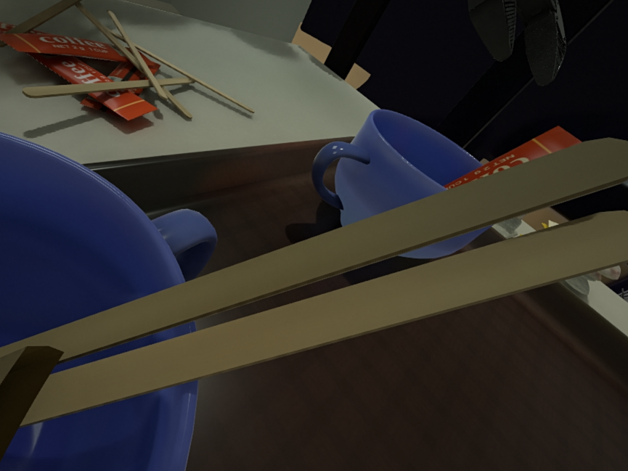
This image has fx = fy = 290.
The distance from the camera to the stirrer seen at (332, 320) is 3.6 cm.
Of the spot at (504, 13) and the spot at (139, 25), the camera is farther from the spot at (504, 13).
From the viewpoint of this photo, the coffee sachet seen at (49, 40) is 14.5 cm away.
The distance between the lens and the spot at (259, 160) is 17.3 cm.
